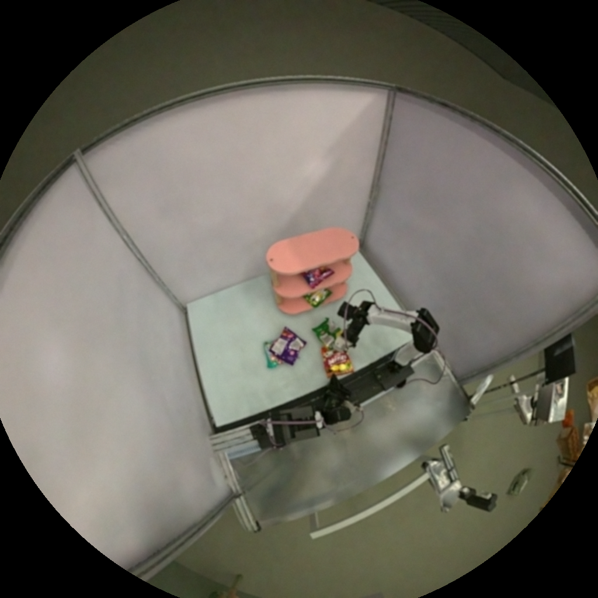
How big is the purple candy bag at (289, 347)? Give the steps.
Real span: about 12.0 cm
Endpoints: (277, 339), (298, 354)
Span in pixels = sqrt((298 - 277)^2 + (354 - 339)^2) = 26 px
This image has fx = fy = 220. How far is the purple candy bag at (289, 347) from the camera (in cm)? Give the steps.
Distance from the camera = focal length * real span / span in pixels = 220 * 12.0 / 26 = 101.5 cm
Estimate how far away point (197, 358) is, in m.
1.021
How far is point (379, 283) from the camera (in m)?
1.234
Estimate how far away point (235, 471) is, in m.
0.742
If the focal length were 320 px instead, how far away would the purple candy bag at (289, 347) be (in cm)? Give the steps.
Distance from the camera = focal length * real span / span in pixels = 320 * 12.0 / 26 = 147.7 cm
